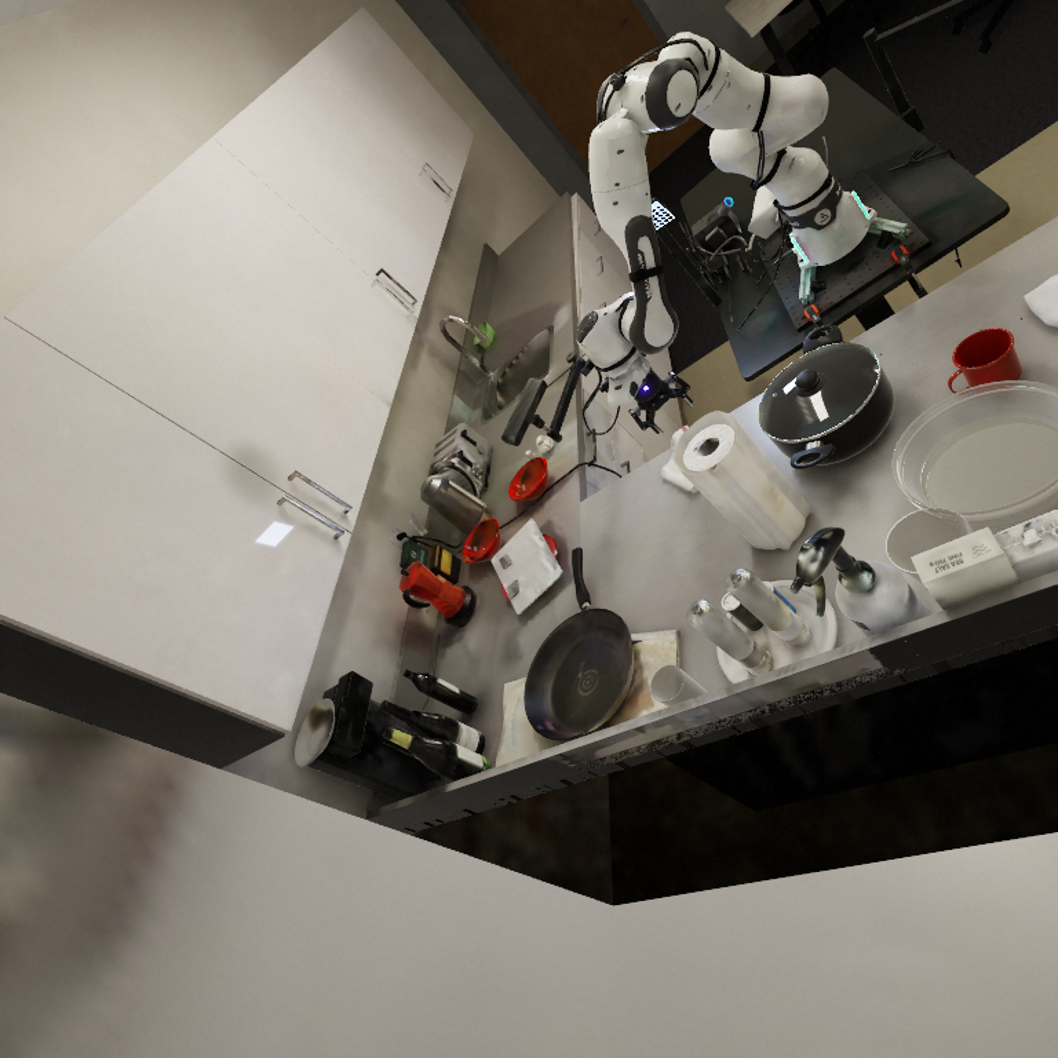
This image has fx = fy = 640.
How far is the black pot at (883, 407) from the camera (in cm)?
118.6
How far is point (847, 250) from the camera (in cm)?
147.0
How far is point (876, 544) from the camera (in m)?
1.148
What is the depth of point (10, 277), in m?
1.561
